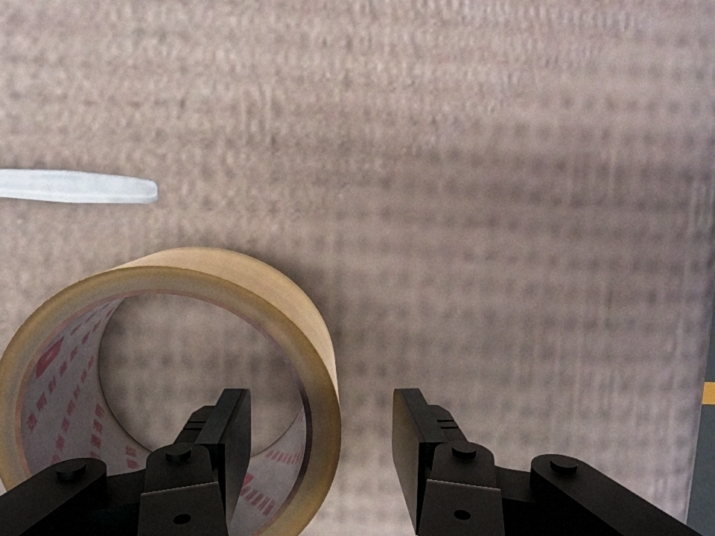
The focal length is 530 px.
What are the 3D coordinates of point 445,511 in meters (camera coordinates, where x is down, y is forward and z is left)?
(0.037, 0.081, -0.013)

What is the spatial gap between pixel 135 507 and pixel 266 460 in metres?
0.093

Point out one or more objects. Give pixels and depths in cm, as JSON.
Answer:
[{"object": "white plastic spoon", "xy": [34, 180], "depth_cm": 17.2}, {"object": "clear tape roll", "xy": [69, 407], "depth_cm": 16.6}]

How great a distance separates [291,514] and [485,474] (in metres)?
0.069

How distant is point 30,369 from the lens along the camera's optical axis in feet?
0.450

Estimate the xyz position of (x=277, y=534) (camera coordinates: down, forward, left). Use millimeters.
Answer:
(74, 147, 22)

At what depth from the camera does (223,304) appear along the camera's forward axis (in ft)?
0.449

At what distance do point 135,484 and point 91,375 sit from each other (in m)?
0.093

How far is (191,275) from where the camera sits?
0.445 ft

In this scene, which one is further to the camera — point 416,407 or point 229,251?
point 229,251

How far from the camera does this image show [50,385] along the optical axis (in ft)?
0.501

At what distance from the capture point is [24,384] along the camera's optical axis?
0.137m

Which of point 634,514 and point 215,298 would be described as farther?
point 215,298

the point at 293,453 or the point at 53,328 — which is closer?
the point at 53,328

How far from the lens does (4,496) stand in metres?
0.090

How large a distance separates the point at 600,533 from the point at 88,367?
161mm

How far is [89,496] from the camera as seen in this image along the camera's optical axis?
94 millimetres

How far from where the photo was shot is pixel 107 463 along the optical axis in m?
0.173
